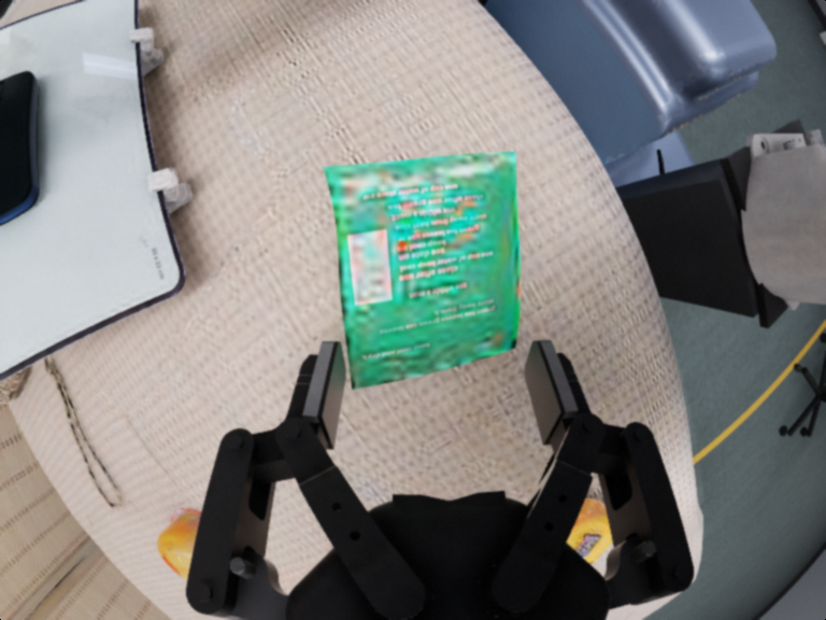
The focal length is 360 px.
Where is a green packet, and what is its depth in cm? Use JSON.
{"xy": [399, 240], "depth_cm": 13.6}
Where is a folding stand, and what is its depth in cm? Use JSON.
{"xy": [181, 193], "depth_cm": 20.0}
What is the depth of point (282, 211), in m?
0.217
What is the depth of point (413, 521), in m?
0.081
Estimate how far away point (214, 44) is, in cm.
19.4
